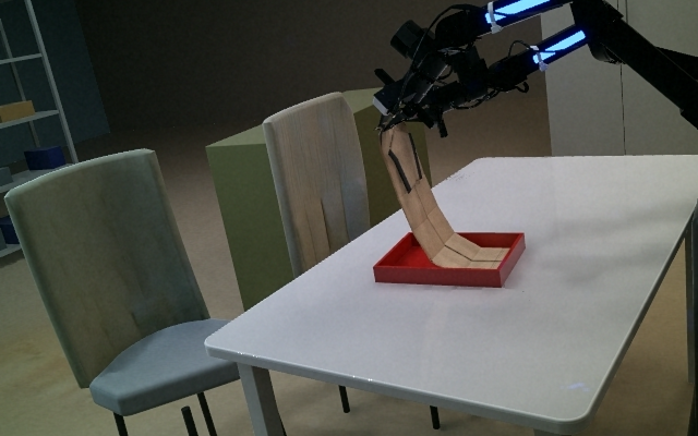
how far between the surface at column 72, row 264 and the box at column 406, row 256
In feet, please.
3.2 ft
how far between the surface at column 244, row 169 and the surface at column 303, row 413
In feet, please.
3.7 ft
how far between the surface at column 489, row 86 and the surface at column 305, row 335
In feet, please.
2.3 ft
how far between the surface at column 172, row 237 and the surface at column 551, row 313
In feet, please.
4.2 ft
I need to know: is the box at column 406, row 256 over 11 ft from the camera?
Nope
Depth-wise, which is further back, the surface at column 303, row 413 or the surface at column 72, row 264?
The surface at column 303, row 413
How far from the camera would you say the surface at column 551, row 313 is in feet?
4.2 ft
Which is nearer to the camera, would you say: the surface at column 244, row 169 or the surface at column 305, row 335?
The surface at column 305, row 335
